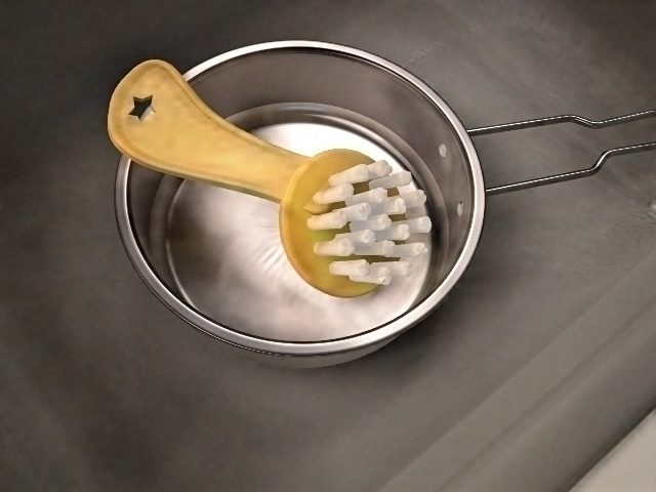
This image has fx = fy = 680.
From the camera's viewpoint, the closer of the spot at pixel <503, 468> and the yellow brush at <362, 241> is the spot at pixel <503, 468>.
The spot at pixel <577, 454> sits 111 millimetres from the camera.
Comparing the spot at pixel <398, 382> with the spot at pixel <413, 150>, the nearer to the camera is the spot at pixel <398, 382>.
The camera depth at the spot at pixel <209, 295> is 196 millimetres.
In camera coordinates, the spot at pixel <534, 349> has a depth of 183 millimetres.
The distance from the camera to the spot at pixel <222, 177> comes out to 182 millimetres.
